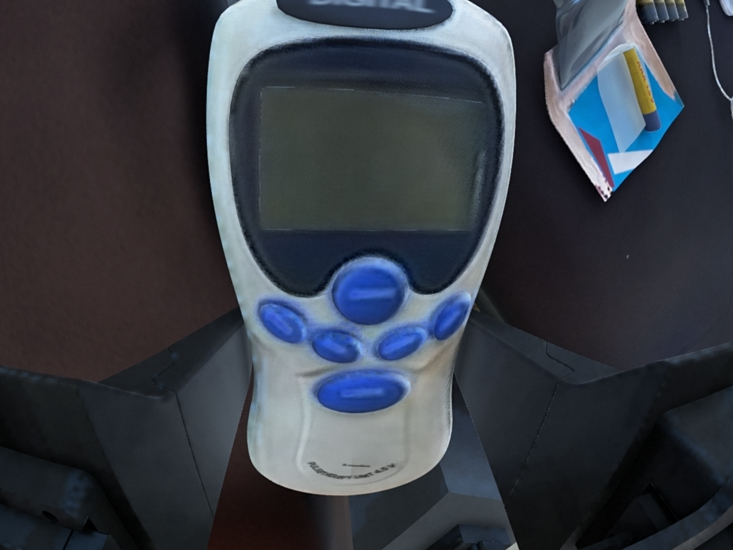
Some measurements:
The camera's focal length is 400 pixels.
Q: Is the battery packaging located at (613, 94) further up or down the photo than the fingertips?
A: Up
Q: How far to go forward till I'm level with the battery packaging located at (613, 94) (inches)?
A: 2.4
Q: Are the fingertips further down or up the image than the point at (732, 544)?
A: Up
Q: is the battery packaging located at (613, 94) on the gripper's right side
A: Yep
